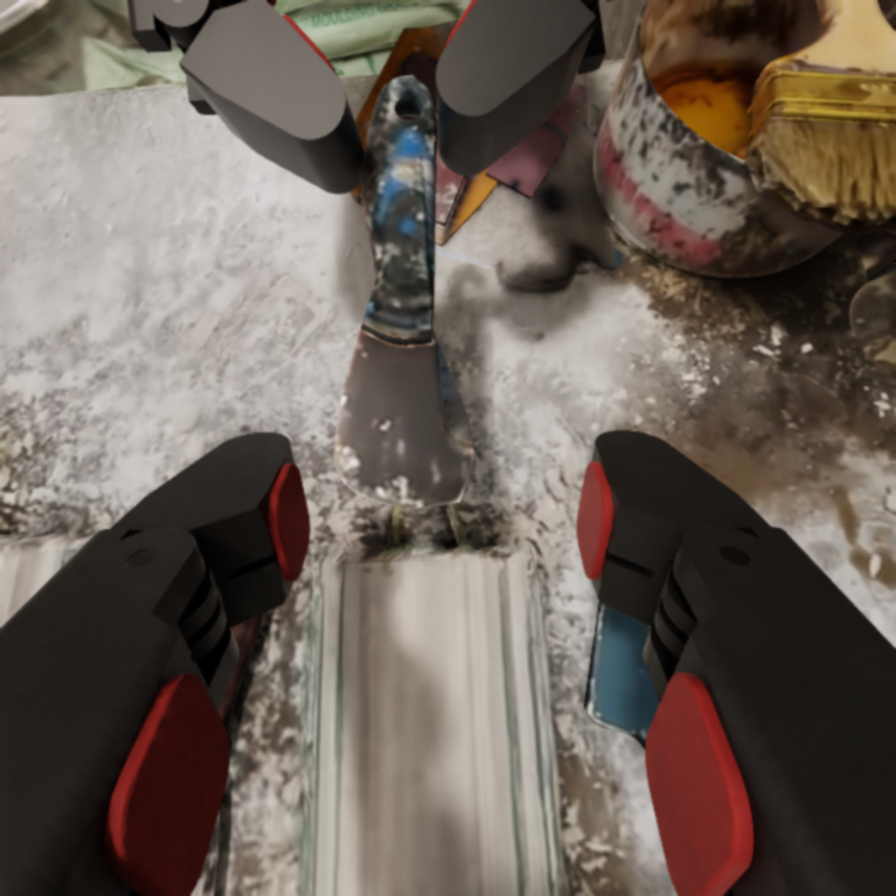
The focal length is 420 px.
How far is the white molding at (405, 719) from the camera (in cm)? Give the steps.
True span ≈ 12.1 cm
Endpoints: (306, 719), (547, 719)
Span in pixels = 547 − 306 = 241 px
Depth = focal length × true span ÷ span in pixels = 420 × 12.1 ÷ 241 = 21.1 cm
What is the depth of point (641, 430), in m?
0.25
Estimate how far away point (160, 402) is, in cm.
26.8
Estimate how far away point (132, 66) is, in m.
0.83
